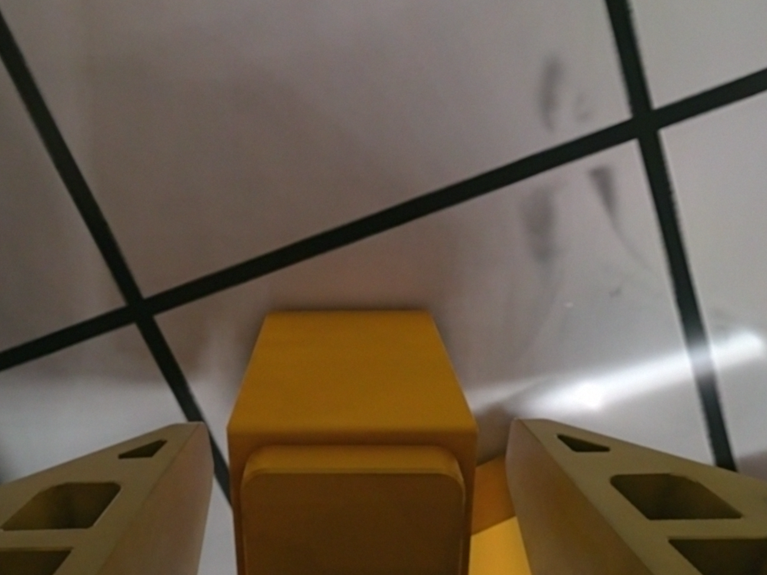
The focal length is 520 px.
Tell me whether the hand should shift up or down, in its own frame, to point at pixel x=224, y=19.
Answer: up
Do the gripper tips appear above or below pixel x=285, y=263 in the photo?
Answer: Below
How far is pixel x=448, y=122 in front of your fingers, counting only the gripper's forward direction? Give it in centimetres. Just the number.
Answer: 2.4
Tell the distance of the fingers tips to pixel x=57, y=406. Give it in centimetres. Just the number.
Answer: 6.4
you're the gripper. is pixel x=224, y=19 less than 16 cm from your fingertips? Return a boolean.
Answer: True
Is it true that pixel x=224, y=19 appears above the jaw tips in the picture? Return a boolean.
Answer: True
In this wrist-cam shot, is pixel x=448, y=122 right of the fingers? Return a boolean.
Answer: True
